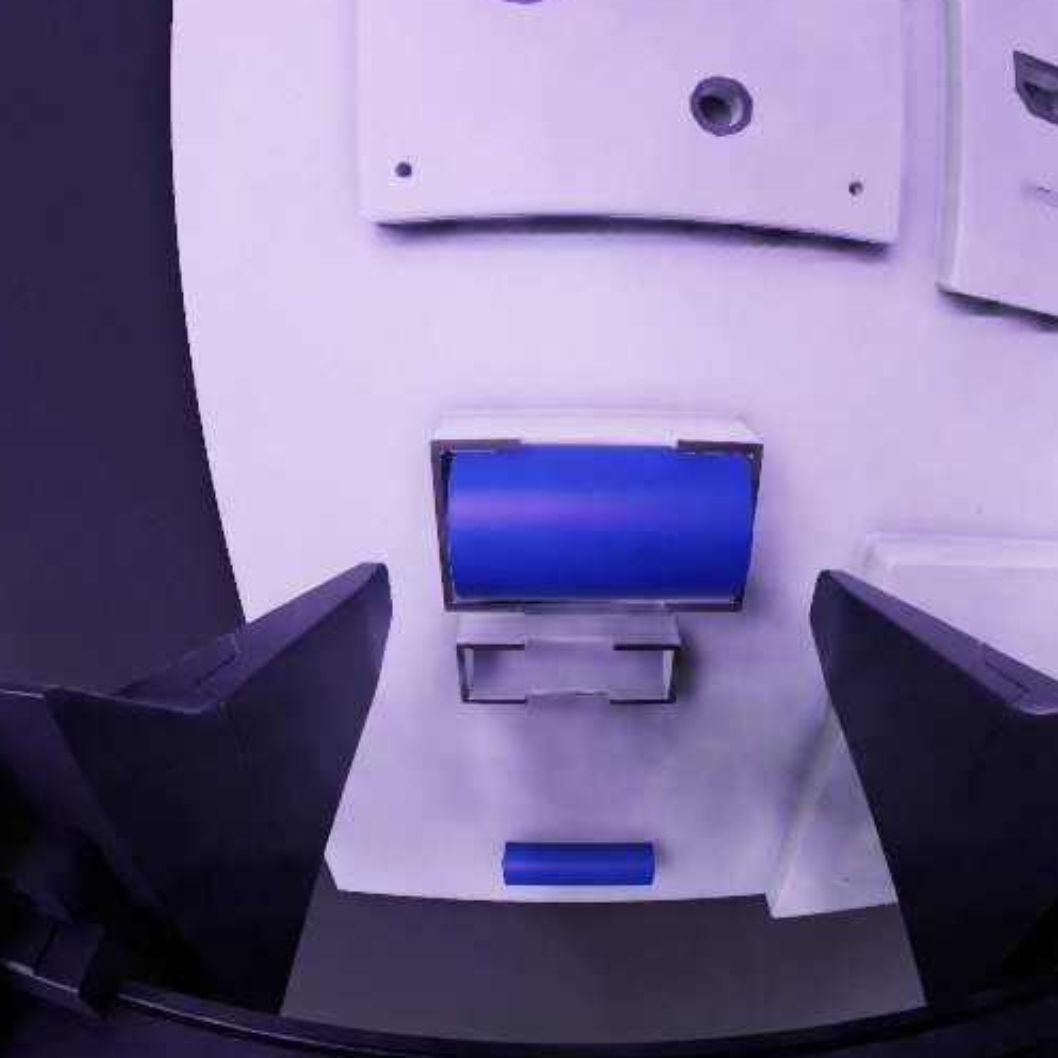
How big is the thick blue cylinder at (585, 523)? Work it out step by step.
Real size ≈ 5.7 cm
Opposite edges: (446, 523), (752, 523)
Apparent size = 752 − 446 = 306 px
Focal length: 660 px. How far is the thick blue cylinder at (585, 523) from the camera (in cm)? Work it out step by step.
Depth = focal length × real size ÷ apparent size = 660 × 5.7 ÷ 306 = 12.3 cm
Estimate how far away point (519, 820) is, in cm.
20.9
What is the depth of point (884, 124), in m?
0.099
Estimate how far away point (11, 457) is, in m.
0.150
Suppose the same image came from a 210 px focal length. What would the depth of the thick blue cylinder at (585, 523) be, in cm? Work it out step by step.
Depth = focal length × real size ÷ apparent size = 210 × 5.7 ÷ 306 = 3.9 cm
